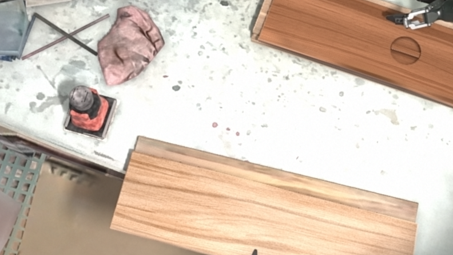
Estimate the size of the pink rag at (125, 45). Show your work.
Real span ≈ 18.1 cm
Opposite edges: (103, 73), (149, 16)
Span in pixels = √((149 - 103)² + (73 - 16)²) = 73 px
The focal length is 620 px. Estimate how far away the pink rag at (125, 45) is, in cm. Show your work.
Distance = focal length · real span / span in pixels = 620 · 18.1 / 73 = 153.7 cm
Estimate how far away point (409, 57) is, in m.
1.43
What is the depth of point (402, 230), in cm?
135.2
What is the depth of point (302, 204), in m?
1.36
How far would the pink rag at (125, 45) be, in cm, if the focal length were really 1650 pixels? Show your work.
Distance = focal length · real span / span in pixels = 1650 · 18.1 / 73 = 409.1 cm
